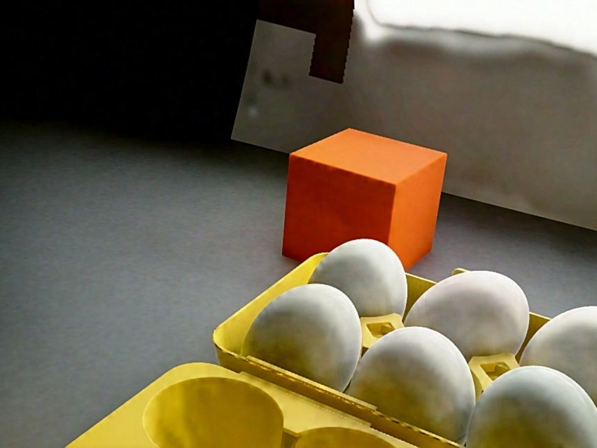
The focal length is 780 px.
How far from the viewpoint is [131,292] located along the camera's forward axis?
0.361 metres

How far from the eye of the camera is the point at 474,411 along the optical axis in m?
0.240

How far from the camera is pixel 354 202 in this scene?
0.373 metres

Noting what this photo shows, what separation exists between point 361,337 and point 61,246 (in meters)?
0.195

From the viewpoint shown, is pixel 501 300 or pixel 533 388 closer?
pixel 533 388

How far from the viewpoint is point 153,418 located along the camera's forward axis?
239 millimetres

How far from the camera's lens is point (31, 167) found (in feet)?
1.621

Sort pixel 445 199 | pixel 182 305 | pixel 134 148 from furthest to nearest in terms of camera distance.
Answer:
pixel 134 148 > pixel 445 199 > pixel 182 305

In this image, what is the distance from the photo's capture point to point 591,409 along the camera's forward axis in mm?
226

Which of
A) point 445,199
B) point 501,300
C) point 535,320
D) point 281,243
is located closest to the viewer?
point 501,300

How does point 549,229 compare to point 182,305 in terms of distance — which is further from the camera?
point 549,229

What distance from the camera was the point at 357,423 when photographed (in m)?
0.235

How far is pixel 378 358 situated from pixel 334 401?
0.019 meters

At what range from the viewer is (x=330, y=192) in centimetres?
37.9

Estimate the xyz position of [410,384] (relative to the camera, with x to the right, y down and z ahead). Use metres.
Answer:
(0.034, 0.049, 0.238)

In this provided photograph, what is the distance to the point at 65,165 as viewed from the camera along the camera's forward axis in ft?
1.647

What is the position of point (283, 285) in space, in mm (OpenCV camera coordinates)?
(-6, 25, 311)

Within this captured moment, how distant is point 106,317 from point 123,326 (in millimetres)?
11

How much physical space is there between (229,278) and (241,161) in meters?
0.169

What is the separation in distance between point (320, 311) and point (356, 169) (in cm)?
12.7

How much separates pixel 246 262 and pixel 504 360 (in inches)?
6.41

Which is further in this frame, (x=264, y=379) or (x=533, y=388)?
(x=264, y=379)

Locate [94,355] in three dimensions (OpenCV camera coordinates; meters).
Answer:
(-0.083, 0.053, 0.314)
